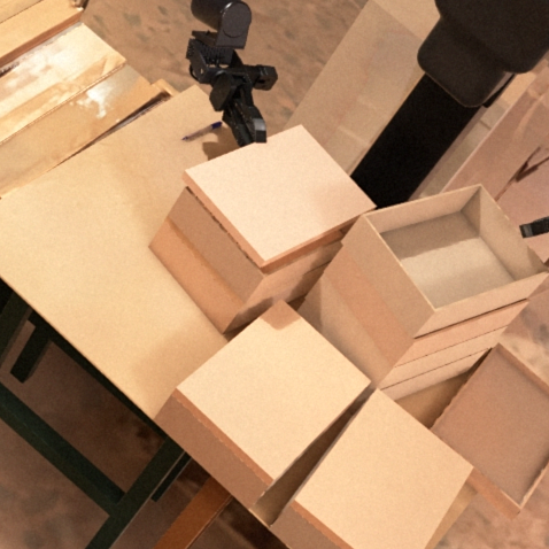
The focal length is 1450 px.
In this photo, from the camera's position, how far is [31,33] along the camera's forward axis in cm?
305.3

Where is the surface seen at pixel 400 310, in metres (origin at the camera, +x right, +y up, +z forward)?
(0.230, -0.066, 2.647)

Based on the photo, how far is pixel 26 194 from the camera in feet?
9.099

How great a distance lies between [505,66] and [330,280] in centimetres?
58.4

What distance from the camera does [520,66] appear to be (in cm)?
290.7

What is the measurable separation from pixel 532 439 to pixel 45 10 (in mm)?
1375

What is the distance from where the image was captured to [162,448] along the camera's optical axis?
299.5cm

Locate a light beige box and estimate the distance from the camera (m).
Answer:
(401, 252), 2.780 m

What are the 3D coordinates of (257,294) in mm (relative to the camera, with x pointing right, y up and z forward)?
(-31, -38, 2717)

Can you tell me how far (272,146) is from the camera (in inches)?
112.58

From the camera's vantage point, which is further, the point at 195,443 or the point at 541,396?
the point at 541,396

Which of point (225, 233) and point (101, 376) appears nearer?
point (225, 233)

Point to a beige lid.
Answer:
(520,446)

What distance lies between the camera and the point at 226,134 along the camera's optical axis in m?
3.166

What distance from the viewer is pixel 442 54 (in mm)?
3014

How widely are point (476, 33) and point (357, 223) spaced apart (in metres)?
0.522

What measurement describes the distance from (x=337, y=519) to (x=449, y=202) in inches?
28.70

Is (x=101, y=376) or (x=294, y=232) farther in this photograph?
(x=101, y=376)

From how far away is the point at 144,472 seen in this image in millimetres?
3059
